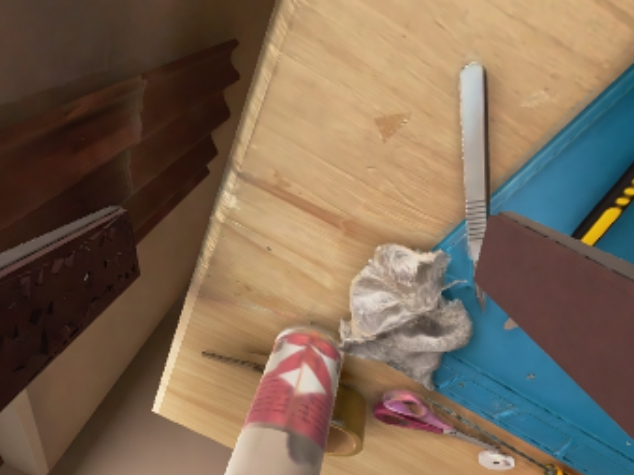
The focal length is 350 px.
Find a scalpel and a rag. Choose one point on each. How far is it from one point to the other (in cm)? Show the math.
Scalpel: at (474, 193), depth ≈ 17.8 cm
Rag: at (395, 290), depth ≈ 21.0 cm
Gap across the image ≈ 6.0 cm
Depth gap = 21.0 − 17.8 = 3.2 cm
Straight-line distance = √(gap across the image² + depth gap²) = √(6.0² + 3.2²) = 6.8 cm
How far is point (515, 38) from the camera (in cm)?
14.1
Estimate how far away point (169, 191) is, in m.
0.545
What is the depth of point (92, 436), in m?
0.942
